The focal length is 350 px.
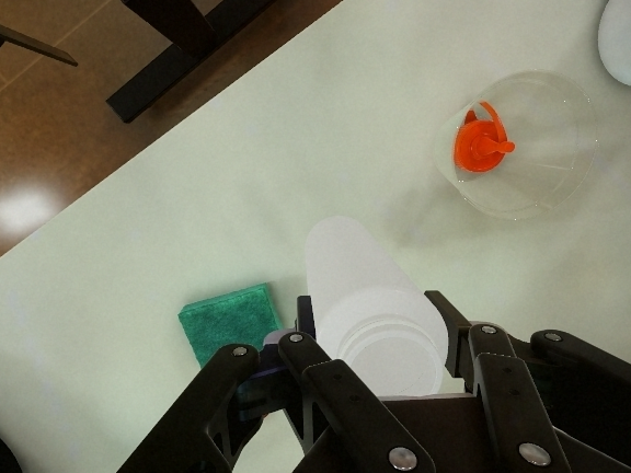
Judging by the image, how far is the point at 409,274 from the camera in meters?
0.331

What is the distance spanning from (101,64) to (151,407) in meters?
0.924

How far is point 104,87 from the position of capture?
3.037 feet

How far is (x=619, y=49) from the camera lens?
268 mm

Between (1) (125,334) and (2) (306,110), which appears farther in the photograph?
(1) (125,334)

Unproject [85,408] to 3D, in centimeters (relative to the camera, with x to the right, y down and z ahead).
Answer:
(-23.4, 17.5, 35.4)

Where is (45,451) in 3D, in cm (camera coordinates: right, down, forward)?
(-28.5, 22.6, 36.6)

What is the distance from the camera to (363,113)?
293 mm

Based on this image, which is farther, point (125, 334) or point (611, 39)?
point (125, 334)

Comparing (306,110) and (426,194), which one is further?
(426,194)

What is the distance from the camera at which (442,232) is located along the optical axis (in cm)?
32.2

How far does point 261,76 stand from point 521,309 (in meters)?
0.318

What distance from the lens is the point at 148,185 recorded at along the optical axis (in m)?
0.300

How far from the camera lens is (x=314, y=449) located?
78 millimetres

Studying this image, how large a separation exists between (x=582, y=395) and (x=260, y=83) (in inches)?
10.80

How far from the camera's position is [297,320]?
140mm

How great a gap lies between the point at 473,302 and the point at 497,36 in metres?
0.227
